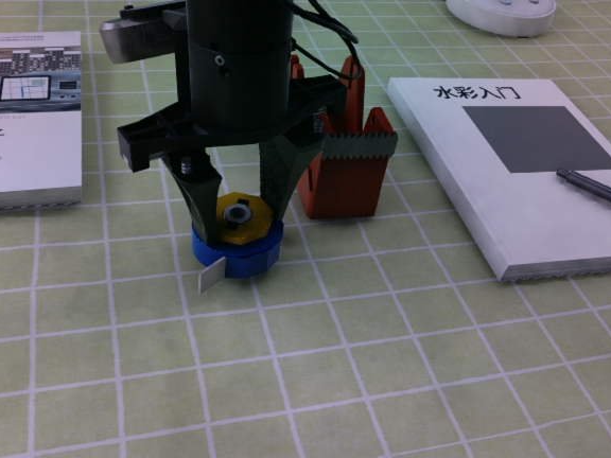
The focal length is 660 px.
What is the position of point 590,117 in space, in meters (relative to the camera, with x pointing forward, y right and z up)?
(0.691, 0.297, 0.117)

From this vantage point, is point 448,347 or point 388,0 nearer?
point 448,347

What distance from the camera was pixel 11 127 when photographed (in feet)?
1.709

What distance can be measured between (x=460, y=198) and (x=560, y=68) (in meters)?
0.325

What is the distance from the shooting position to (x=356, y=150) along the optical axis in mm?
472

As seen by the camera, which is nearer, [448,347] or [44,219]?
[448,347]

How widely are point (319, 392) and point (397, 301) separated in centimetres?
9.7

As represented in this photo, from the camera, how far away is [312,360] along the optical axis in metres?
0.417

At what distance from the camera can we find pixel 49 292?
0.430m

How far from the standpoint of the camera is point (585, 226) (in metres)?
0.528

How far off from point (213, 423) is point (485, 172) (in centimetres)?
32.0

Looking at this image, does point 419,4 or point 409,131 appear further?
point 419,4

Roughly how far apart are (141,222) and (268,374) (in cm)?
16.1

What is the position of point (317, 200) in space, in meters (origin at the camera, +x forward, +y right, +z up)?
(0.502, 0.009, 0.021)

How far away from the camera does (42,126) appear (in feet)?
1.728

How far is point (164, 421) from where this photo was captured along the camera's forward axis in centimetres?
37.3

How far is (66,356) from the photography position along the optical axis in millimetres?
396
